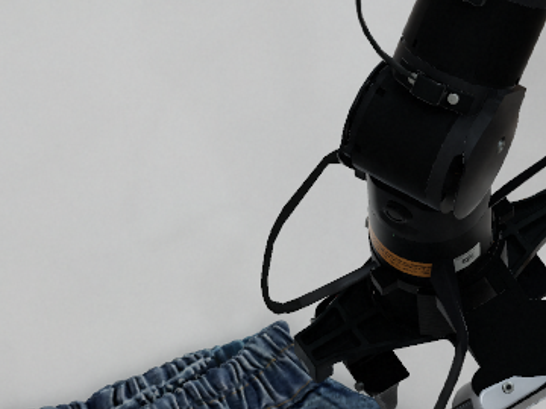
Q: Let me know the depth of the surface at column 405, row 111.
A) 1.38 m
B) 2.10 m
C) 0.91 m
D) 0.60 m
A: B) 2.10 m
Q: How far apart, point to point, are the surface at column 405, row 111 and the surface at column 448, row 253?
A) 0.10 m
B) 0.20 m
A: A) 0.10 m
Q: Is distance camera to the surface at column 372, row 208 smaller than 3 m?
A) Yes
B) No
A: A) Yes
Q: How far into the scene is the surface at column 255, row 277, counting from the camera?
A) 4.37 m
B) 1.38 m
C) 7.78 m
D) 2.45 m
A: D) 2.45 m
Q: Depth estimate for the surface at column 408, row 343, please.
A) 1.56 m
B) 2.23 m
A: B) 2.23 m
